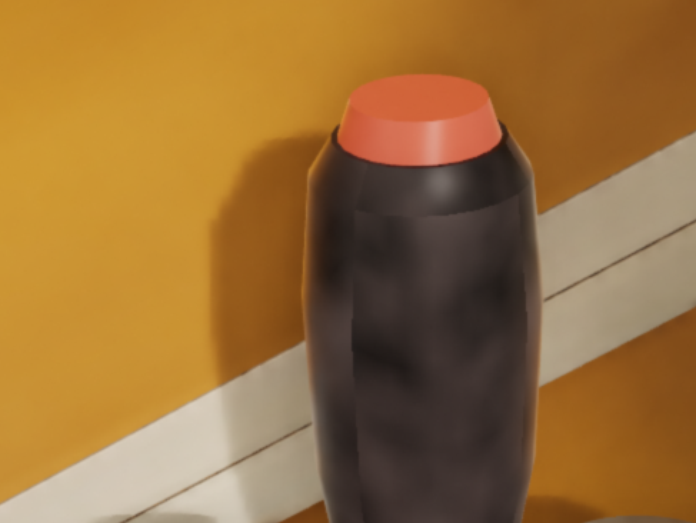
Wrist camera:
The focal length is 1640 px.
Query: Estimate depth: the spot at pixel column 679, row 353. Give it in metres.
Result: 0.228 m from the camera.
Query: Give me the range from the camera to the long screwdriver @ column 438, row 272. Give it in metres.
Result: Its depth is about 0.159 m.
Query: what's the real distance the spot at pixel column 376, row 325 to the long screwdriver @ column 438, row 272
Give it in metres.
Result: Looks like 0.008 m.
